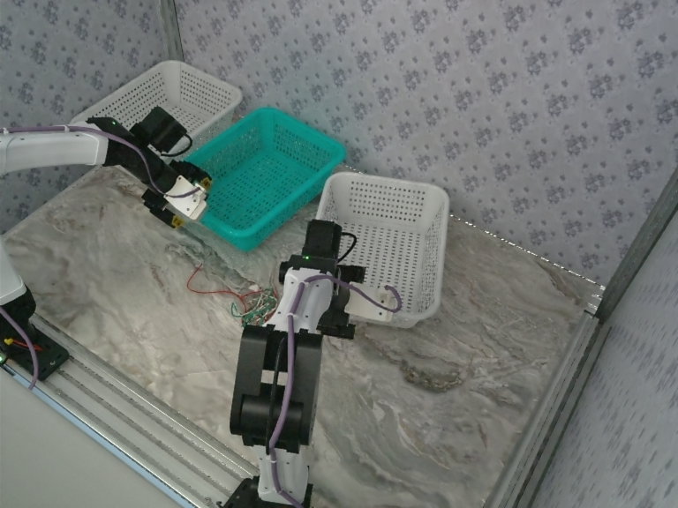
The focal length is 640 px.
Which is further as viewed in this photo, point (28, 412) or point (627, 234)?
point (627, 234)

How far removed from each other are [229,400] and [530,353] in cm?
57.4

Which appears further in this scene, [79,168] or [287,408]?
[79,168]

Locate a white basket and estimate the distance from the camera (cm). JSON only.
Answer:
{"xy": [432, 235], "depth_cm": 135.3}

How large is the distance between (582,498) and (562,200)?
0.728 m

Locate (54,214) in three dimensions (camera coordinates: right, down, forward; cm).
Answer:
(-63.3, -8.7, 143.1)

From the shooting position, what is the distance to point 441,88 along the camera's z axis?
127.9 cm

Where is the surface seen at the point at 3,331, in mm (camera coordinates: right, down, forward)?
(-590, 136, 1130)

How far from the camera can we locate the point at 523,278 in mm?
1358

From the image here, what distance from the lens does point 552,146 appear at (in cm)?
122.3

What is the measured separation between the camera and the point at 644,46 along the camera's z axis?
101.1 cm

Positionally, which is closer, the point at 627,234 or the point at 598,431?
the point at 598,431

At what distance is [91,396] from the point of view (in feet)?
3.817

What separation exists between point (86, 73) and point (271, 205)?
514 mm

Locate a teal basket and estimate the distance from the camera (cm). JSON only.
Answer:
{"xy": [239, 237], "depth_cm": 131.2}

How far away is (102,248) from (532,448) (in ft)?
3.105

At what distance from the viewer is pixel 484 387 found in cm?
118.8

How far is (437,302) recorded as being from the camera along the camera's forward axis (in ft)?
3.850

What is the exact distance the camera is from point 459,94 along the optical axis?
126.5cm
